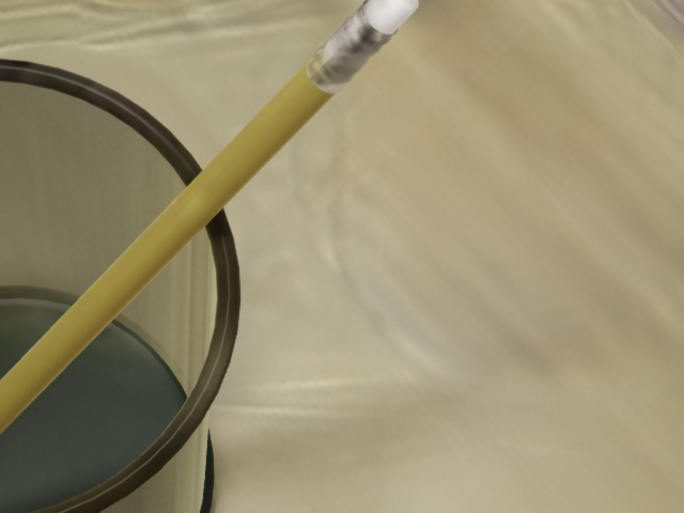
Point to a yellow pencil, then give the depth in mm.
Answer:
[233, 167], 466 mm

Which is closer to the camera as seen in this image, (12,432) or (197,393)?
(197,393)

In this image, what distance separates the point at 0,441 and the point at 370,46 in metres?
0.160

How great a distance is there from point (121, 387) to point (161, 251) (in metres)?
0.097

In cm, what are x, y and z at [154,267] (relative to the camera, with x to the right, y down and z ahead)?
(-3.3, 0.2, 48.4)

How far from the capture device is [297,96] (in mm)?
455

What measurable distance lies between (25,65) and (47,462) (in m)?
0.105

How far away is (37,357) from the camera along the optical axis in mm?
504

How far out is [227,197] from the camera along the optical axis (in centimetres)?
47.1

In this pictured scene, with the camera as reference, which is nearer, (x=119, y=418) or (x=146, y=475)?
(x=146, y=475)

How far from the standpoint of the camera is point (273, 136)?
1.510ft

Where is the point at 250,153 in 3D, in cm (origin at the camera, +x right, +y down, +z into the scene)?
(-1.6, -1.8, 46.4)

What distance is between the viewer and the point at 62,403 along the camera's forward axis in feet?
1.870

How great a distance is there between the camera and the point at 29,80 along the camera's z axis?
493mm

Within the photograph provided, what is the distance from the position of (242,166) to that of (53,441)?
122 mm

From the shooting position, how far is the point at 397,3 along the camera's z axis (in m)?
0.439

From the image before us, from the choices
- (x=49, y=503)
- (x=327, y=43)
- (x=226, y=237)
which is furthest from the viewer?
(x=49, y=503)

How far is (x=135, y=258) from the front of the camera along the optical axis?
484mm
